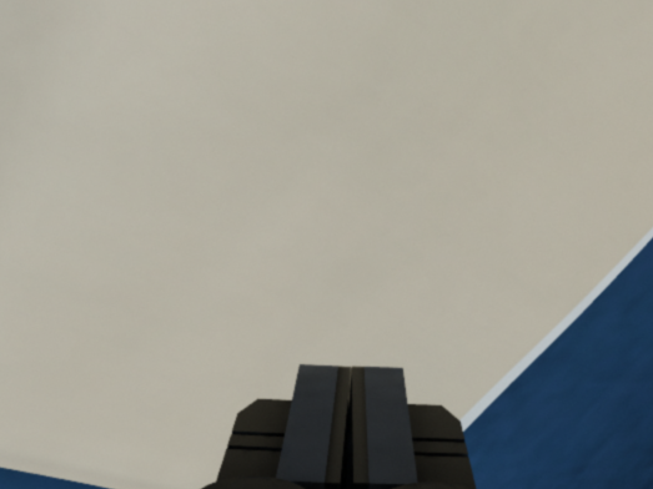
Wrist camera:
- the camera and the spot at (108,162) less than 10 cm apart? Write 1 for yes and 0 for no.
- 0
- the camera and the spot at (259,337) more than 20 cm apart? Write 1 for yes and 0 for no.
- 1
- Range to the spot at (297,483)? Answer in a sentence.
- The estimated depth of the spot at (297,483) from the camera is 12.4 cm.
